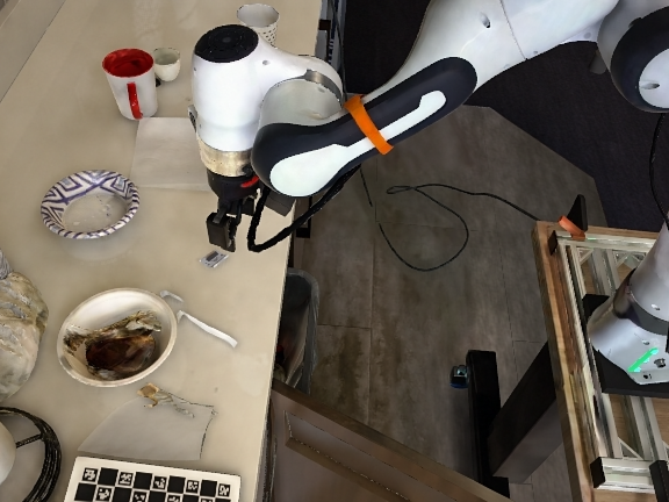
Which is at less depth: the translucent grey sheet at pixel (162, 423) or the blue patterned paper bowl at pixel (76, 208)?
The translucent grey sheet.
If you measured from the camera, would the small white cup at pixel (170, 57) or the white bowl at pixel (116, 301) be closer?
The white bowl.
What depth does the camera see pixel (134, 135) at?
117.4 cm.
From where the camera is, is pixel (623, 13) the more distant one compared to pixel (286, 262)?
No.
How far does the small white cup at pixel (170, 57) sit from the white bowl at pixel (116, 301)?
61.8 cm.
